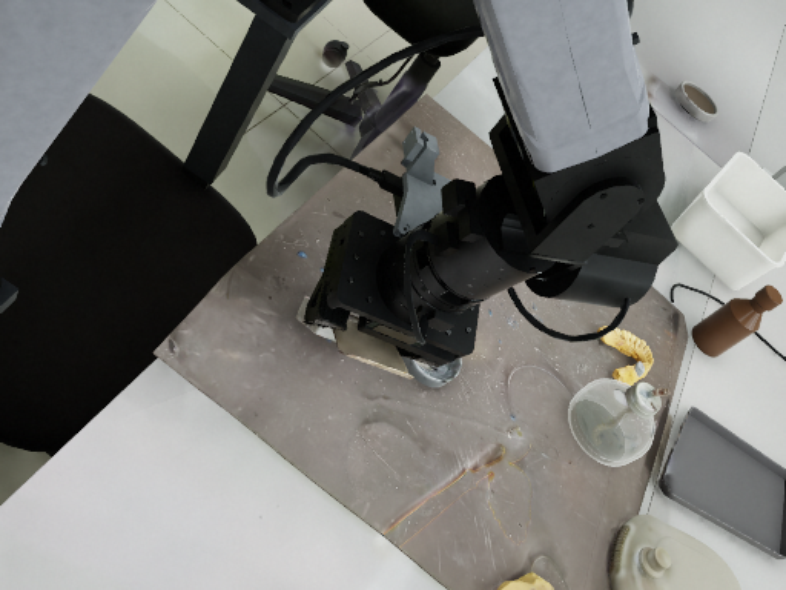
the brown bottle width estimate - 3.8 cm
the glass alcohol lamp at (605, 418) width estimate - 5.1 cm
the glass alcohol lamp at (605, 418) depth - 67.9 cm
which bigger the brown bottle or the glass alcohol lamp at (605, 418) - the brown bottle
